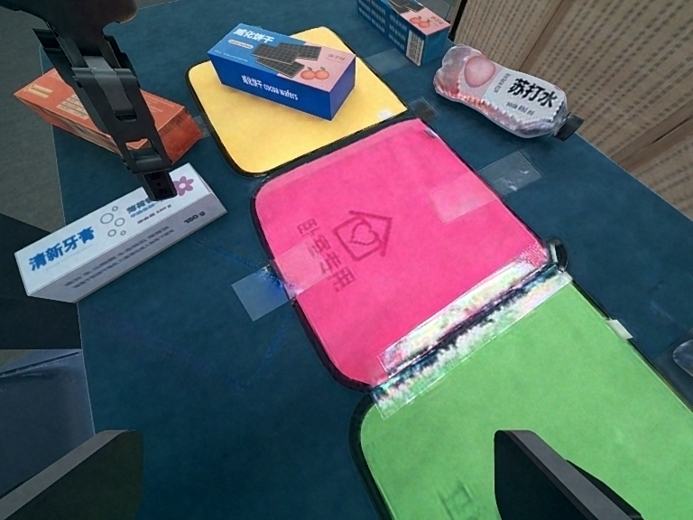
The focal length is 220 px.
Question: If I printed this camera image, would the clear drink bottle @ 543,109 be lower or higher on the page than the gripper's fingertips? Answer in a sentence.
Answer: The clear drink bottle @ 543,109 is higher in the camera image.

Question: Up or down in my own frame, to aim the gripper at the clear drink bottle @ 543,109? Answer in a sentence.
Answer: For pointing at the clear drink bottle @ 543,109, the required vertical shift in the gripper's frame is up.

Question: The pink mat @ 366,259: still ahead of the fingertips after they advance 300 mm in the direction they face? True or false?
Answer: False.

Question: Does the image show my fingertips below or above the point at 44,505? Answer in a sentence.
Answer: In the image, the fingertips are above the point at 44,505.

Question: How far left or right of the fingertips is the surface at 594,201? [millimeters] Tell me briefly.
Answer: 342 mm right, more or less.

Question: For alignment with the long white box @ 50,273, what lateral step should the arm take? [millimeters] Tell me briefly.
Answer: About 286 mm left.

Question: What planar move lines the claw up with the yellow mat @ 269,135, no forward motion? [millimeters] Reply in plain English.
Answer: Needs 111 mm left and 245 mm up to point at the yellow mat @ 269,135.

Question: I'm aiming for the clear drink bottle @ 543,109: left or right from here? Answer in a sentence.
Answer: The answer is right.

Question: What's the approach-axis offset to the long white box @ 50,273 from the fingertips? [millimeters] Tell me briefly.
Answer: Roughly 159 mm ahead of the tips.

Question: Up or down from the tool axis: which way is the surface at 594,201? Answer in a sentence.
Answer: In the tool frame, the vertical direction toward the surface at 594,201 is up.

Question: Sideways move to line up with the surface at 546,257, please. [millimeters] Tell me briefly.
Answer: Something like 247 mm right.

